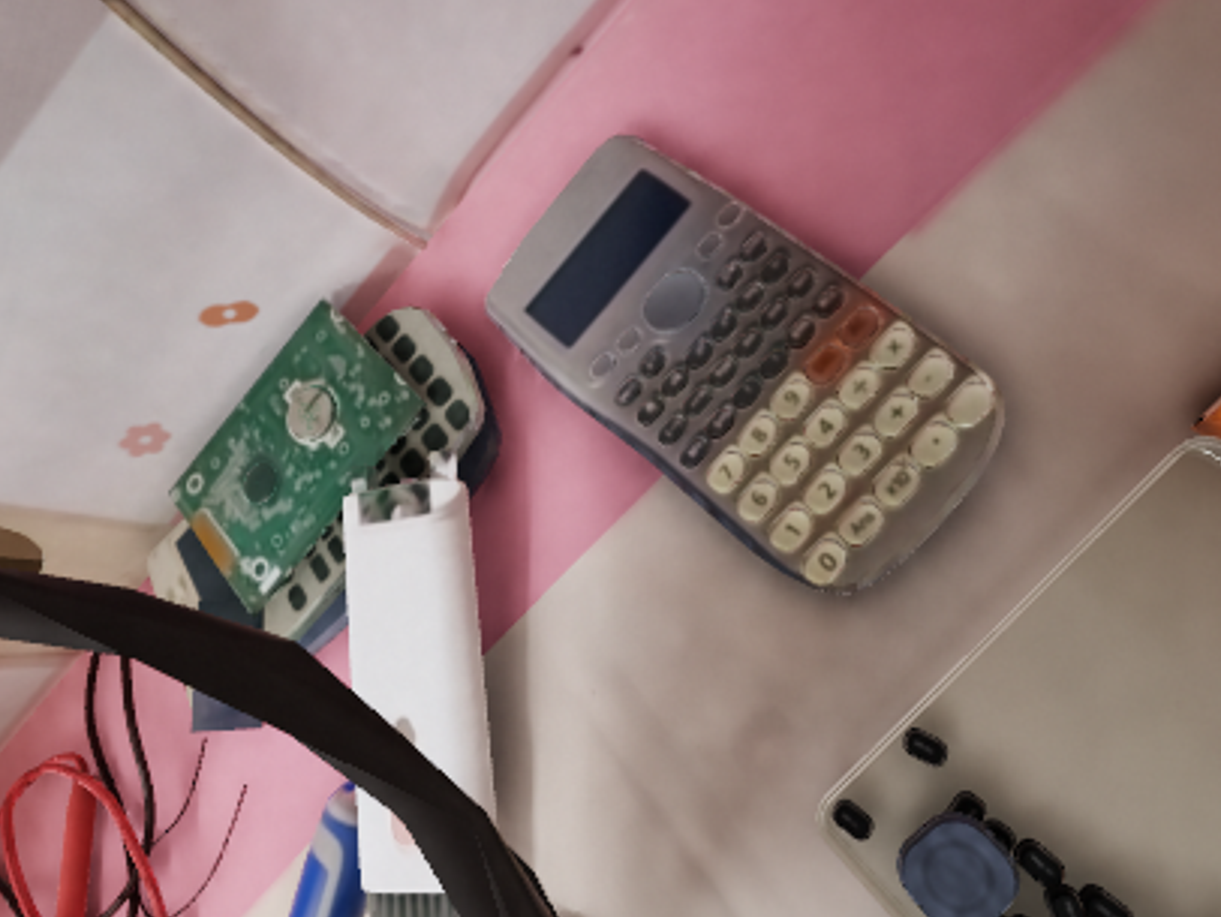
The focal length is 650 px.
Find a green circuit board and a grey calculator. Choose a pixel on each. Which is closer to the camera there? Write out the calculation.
Green circuit board: at (257, 467), depth ≈ 23.6 cm
Grey calculator: at (732, 395), depth ≈ 18.5 cm
Compare the depths: 18.5 < 23.6
Closer: grey calculator
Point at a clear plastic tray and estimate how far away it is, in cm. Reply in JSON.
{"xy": [1204, 686], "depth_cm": 13.7}
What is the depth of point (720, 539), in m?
0.188
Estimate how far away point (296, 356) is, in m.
0.242
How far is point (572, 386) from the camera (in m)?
0.207
